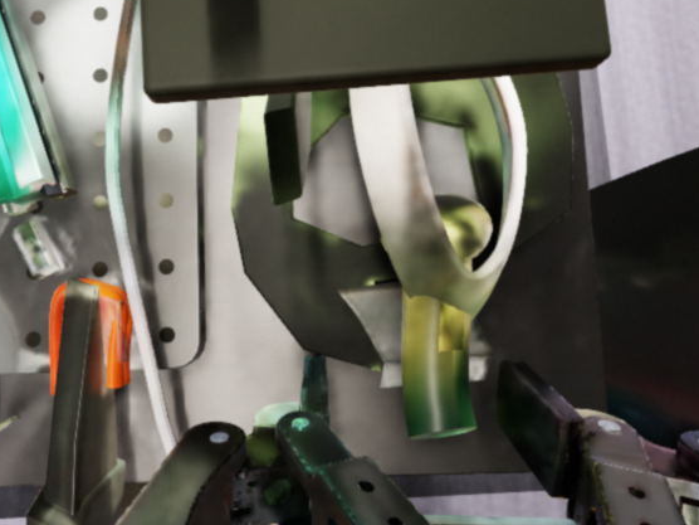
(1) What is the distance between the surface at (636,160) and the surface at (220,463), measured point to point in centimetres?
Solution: About 121.8 cm
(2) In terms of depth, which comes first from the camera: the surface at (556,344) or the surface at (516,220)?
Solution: The surface at (516,220)
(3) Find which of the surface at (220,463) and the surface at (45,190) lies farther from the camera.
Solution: The surface at (45,190)
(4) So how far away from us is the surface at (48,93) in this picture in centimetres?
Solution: About 17.7 cm
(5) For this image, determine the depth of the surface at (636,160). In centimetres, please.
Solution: About 111.5 cm
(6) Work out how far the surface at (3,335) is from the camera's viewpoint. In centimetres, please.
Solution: About 17.0 cm
